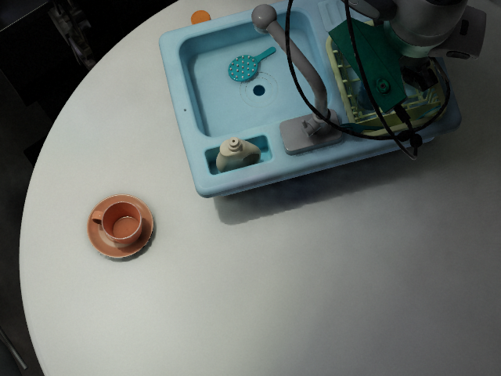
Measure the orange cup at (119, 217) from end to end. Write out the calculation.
Real size ≈ 6.3 cm
Opposite edges: (108, 207), (139, 237)
Size in the image = √((139 − 108)² + (237 − 207)²) = 43 px
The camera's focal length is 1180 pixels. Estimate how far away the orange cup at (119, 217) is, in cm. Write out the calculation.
Distance from the camera = focal length × real size / size in the image = 1180 × 6.3 / 43 = 172.9 cm
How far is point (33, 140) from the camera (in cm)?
301.1
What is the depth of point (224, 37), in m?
1.777
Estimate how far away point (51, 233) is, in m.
1.765
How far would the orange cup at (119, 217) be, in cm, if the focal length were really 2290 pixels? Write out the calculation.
Distance from the camera = focal length × real size / size in the image = 2290 × 6.3 / 43 = 335.5 cm
